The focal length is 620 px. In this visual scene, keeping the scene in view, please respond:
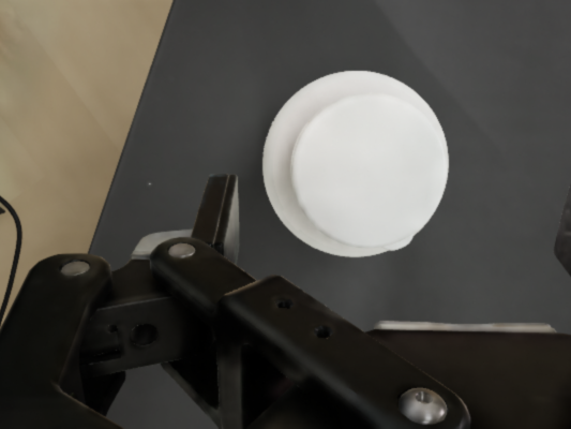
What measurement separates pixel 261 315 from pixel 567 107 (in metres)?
0.210

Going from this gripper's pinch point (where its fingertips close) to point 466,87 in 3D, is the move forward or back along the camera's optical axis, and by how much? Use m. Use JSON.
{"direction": "forward", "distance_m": 0.078}

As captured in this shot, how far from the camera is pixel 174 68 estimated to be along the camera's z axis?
9.83 inches

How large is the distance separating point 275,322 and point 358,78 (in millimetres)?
103

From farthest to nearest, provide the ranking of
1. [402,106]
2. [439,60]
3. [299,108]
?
[439,60]
[299,108]
[402,106]

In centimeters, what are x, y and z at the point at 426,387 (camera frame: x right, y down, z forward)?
(1.8, 2.2, 7.8)

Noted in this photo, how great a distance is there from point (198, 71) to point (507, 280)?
0.156 m

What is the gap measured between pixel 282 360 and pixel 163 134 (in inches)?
7.15

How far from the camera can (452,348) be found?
95mm

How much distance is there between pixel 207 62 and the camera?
0.249m

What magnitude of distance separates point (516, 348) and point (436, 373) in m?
0.015

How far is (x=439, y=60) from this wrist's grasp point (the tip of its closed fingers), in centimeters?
10.1

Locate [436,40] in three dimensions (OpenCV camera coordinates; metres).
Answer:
(0.061, -0.070, 0.249)

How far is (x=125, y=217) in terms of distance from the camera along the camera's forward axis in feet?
0.845

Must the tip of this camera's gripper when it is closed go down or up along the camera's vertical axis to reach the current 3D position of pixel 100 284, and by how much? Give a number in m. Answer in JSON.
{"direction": "down", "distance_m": 0.018}

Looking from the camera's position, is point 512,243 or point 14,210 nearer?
point 512,243

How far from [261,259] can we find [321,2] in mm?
107

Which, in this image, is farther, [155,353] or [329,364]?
[155,353]

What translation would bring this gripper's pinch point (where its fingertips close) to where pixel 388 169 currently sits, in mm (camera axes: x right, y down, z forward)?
(-4, -5, -18)

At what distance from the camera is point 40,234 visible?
100.1 centimetres

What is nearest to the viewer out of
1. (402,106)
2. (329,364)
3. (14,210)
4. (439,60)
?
(329,364)

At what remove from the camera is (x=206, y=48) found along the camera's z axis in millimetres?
249

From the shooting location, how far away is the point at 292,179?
15.6 centimetres

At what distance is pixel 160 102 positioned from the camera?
0.825 ft

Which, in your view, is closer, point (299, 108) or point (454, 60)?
point (299, 108)

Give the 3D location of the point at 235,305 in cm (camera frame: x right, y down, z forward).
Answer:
(-0.8, 1.4, 9.4)

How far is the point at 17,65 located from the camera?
0.965 meters
